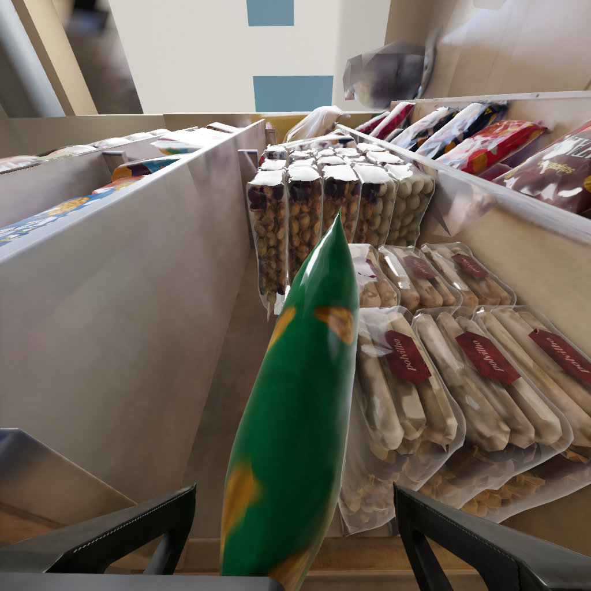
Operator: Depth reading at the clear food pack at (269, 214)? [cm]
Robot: 34.9
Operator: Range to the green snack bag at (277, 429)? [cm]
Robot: 9.8
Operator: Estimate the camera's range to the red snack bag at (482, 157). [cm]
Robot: 55.3
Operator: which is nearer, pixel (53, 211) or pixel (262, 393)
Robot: pixel (262, 393)
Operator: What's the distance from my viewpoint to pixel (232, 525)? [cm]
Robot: 8.1
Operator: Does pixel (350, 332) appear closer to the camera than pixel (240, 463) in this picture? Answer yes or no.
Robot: No.
